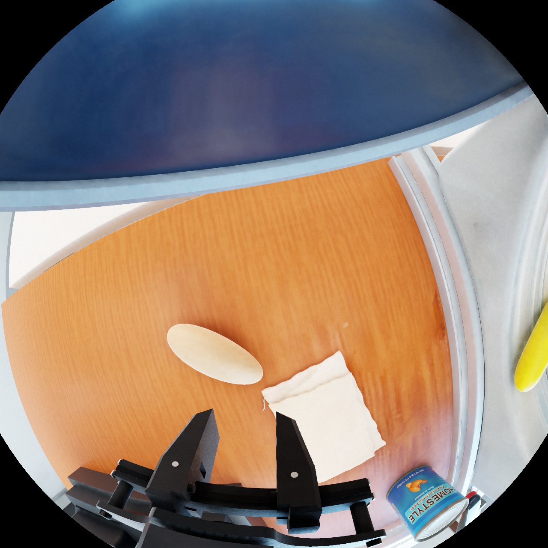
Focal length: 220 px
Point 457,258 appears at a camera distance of 13.5cm.
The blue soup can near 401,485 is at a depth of 12.6cm.
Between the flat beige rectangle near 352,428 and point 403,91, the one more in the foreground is point 403,91.
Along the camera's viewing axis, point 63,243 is 17.7cm out.
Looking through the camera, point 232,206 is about 17.4cm away.
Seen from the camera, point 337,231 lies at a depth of 17.4cm.
